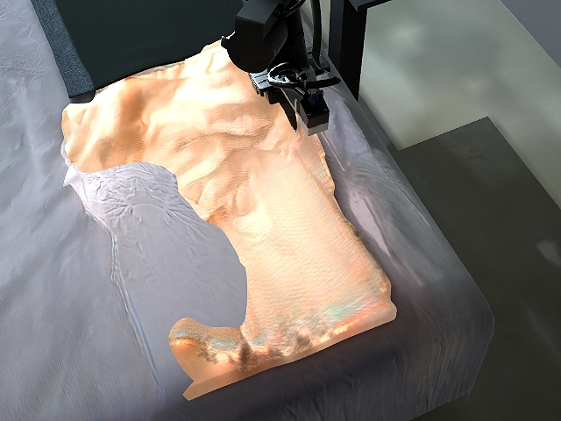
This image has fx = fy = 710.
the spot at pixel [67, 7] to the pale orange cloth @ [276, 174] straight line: 49.4 cm
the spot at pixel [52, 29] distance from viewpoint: 117.3 cm
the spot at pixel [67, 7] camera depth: 119.6 cm
